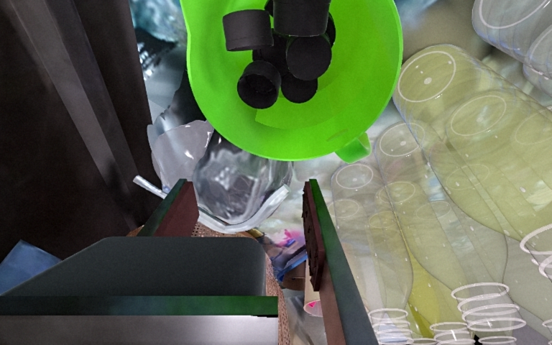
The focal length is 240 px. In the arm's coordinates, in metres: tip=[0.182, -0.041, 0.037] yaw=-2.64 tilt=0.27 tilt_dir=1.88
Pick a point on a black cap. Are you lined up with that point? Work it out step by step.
Black cap: at (264, 88)
Going straight down, the gripper lands at: (267, 85)
Gap right in the picture ≈ -0.003 m
Gap up in the picture ≈ -0.004 m
Picture right, in the arm's axes = (cos(yaw), sin(yaw)) = (cos(-2.64), sin(-2.64)) = (-0.877, -0.481)
Picture up, in the arm's axes = (-sin(yaw), cos(yaw)) = (0.481, -0.877)
Move = gap right × picture right + gap up × picture up = -0.003 × (-0.877, -0.481) + (-0.004) × (0.481, -0.877) = (0.001, 0.005) m
New position = tip + move = (0.182, -0.041) + (0.001, 0.005) = (0.183, -0.036) m
Length of the move = √(0.001² + 0.005²) = 0.005 m
Lined up (within 0.02 m)? 0.005 < 0.02, so yes
